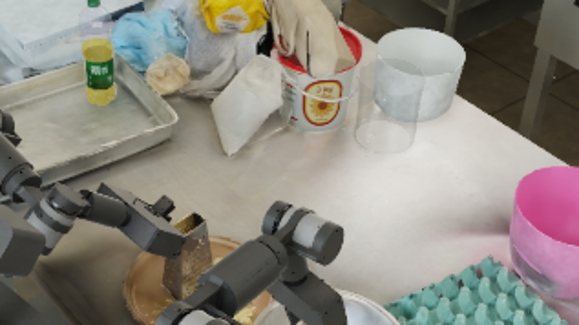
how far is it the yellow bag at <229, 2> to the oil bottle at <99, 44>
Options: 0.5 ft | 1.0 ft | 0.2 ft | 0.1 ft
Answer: 1.0 ft
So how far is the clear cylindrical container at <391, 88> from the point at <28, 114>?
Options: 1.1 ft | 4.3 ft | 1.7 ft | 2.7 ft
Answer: 2.7 ft
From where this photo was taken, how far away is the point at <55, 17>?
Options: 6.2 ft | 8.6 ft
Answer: 8.6 ft
